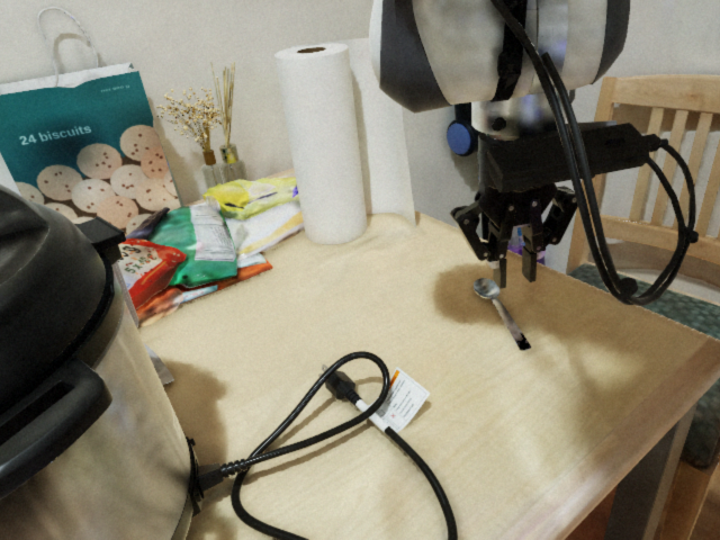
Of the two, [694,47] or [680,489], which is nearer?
[680,489]

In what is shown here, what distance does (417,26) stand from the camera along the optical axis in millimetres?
351

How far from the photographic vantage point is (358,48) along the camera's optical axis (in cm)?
78.7

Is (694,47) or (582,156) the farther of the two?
(694,47)

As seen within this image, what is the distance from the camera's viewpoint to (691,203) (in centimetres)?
48.4

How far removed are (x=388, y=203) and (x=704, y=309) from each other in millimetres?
694

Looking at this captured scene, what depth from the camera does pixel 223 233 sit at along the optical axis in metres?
0.832

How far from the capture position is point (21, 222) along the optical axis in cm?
34.0

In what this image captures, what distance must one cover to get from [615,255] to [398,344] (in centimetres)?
100.5

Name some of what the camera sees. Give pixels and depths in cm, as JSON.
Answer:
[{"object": "white paper towel roll", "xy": [359, 126], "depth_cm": 85.5}, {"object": "yellow snack bag", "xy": [272, 190], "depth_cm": 91.6}, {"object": "green snack bag", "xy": [185, 225], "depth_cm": 83.3}, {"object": "spoon", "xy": [484, 289], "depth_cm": 69.9}]

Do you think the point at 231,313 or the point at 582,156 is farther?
the point at 231,313

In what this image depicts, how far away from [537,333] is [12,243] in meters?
0.513

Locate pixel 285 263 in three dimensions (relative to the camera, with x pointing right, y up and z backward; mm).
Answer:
(-113, 9, -818)

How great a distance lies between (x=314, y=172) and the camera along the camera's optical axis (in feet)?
2.586

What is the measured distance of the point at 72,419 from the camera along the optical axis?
0.266 m

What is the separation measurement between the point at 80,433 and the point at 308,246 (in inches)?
23.67

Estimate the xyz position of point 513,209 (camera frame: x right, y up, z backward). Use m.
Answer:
(0.157, 0.061, -0.543)

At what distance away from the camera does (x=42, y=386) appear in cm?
28.2
